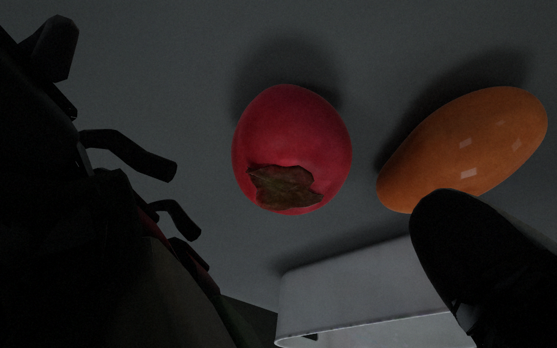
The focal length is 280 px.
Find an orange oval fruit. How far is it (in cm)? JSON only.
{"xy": [511, 126], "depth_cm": 16.1}
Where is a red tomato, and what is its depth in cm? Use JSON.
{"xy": [300, 130], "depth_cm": 15.0}
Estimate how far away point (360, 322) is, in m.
0.31
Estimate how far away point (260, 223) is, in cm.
32.8
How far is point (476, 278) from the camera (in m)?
0.07
